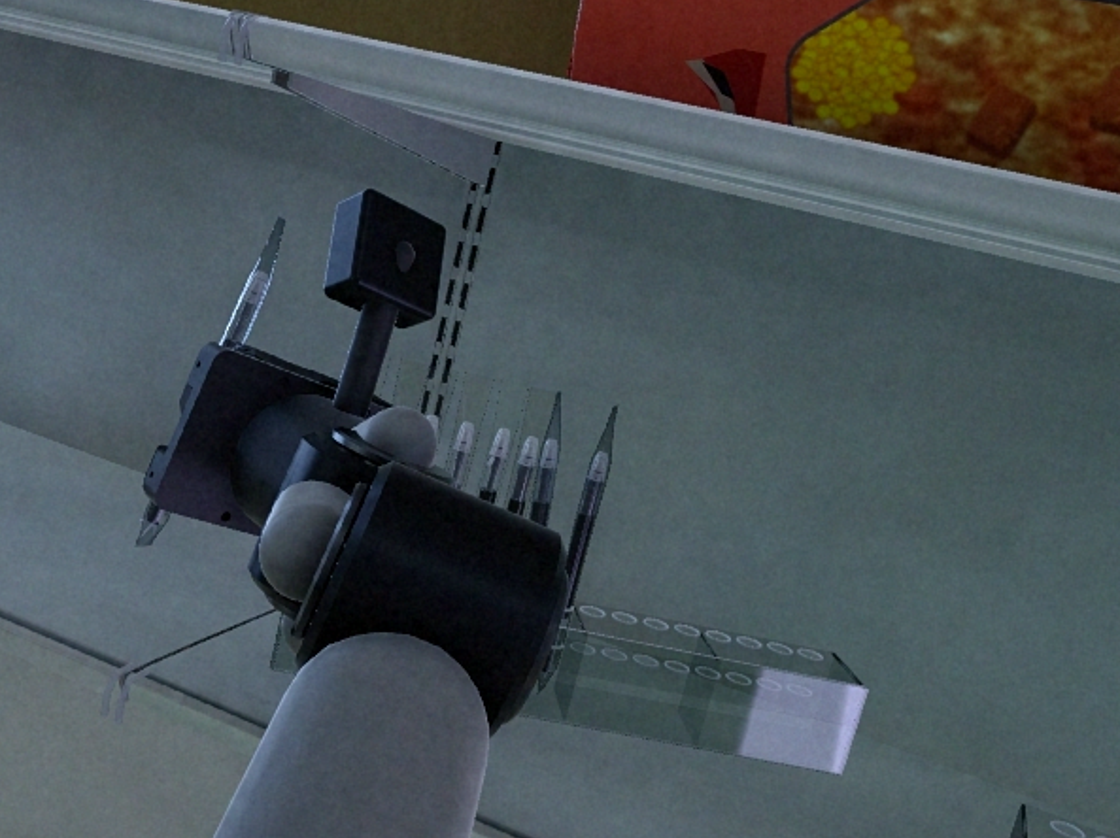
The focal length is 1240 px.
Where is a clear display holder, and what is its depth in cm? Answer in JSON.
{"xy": [780, 704], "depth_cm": 64.3}
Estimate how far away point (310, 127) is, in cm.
82.1
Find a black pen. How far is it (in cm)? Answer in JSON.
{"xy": [240, 327], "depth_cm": 55.0}
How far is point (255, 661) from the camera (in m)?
0.621
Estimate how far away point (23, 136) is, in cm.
90.9
